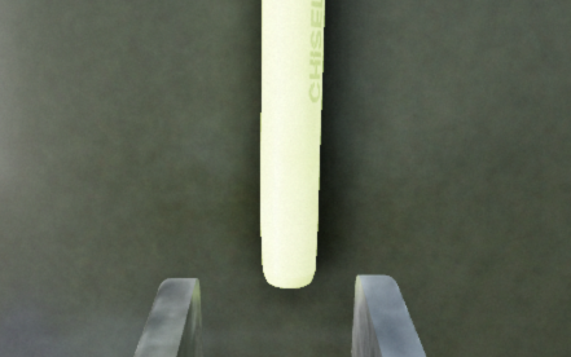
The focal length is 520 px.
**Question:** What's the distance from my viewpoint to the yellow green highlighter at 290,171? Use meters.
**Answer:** 0.116

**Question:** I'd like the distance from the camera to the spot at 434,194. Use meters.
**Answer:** 0.131

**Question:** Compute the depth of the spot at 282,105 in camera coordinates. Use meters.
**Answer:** 0.114

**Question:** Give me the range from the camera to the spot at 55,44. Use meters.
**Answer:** 0.124

